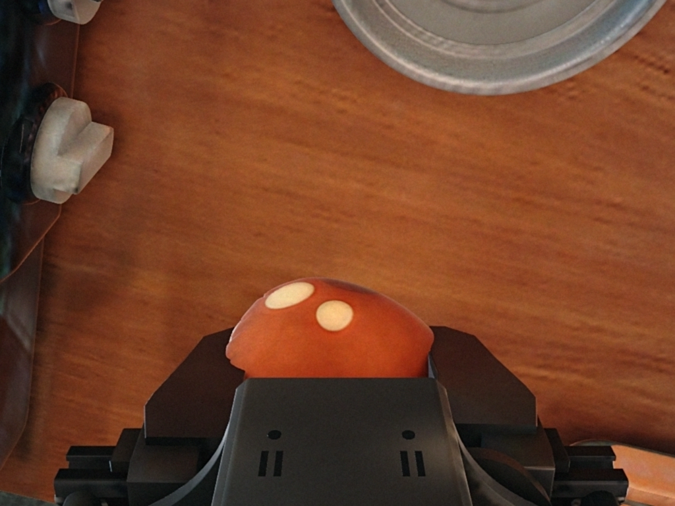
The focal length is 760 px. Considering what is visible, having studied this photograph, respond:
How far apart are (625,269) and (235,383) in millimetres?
137

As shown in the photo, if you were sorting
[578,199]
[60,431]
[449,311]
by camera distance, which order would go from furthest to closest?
[60,431] > [449,311] > [578,199]

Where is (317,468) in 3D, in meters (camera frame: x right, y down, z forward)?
(-0.002, 0.025, 0.087)

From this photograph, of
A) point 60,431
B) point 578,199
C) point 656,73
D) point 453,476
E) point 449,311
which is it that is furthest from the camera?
point 60,431

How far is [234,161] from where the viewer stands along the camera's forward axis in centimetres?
21.9

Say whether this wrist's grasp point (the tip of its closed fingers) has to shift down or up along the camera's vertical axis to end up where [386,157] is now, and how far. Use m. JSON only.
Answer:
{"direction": "up", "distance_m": 0.054}

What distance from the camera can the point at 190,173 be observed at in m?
0.22

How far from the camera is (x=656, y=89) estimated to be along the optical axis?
201mm

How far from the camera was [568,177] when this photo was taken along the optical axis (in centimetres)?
21.5

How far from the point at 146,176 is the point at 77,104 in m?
0.04

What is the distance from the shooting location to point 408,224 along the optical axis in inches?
8.91

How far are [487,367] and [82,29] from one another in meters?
0.14

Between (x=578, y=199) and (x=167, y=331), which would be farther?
(x=167, y=331)

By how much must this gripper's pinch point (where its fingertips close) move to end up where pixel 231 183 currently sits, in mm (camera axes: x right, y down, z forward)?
(-31, -47, 47)

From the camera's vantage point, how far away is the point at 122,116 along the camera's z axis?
0.703 feet

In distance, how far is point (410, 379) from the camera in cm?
10.3

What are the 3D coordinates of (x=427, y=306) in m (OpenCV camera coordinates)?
(0.029, 0.017, 0.241)

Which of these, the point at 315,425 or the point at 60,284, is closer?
the point at 315,425

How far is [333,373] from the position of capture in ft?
0.49

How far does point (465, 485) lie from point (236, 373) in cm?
7.3

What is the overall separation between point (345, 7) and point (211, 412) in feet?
0.25

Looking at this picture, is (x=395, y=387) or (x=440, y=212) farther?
(x=440, y=212)

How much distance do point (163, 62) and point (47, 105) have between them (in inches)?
1.40

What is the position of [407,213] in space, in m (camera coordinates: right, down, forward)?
(0.021, -0.012, 0.224)

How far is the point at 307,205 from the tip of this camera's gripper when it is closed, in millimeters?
64

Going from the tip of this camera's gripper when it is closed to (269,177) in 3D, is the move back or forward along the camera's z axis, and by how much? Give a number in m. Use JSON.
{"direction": "forward", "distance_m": 0.045}

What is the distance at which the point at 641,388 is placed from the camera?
252mm
